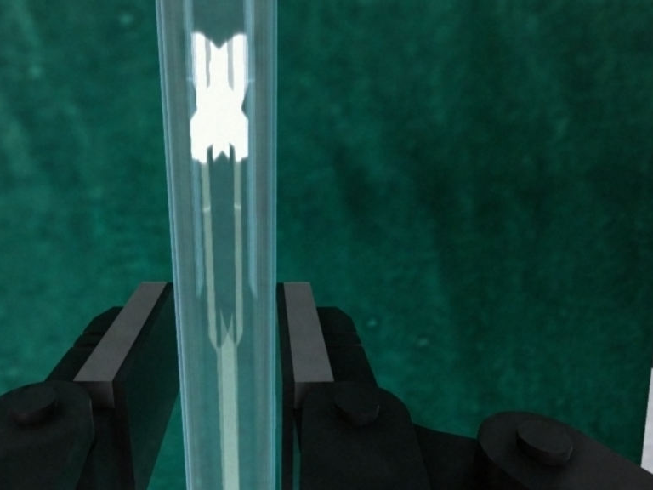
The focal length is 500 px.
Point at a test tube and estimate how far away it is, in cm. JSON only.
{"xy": [223, 220], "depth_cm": 7.9}
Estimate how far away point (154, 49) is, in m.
0.160
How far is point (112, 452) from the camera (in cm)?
6.4
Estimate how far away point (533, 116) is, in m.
0.166
